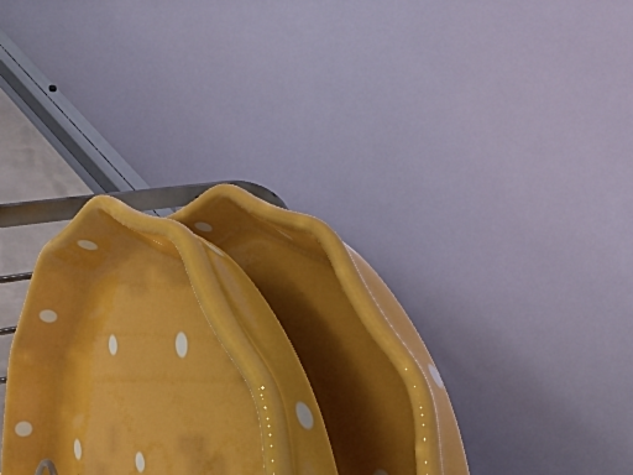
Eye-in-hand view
<question>Checking: how far is the point at (228, 236) from the point at (362, 368)? In inches, please. Return JSON.</question>
<answer>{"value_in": 2.9}</answer>
<question>Which is farther out, the point at (376, 52) or the point at (127, 402)? Return JSON.</question>
<answer>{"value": "point at (376, 52)"}</answer>
<question>The point at (344, 225) — depth? In inches, please. Return JSON.</question>
<answer>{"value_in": 16.4}</answer>
<question>Is the point at (240, 30) more remote from the camera than the point at (228, 236)? Return JSON.</question>
<answer>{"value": true}</answer>
<question>what depth is the point at (89, 251) at
In inches, please. Return JSON.</question>
<answer>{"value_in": 9.6}</answer>
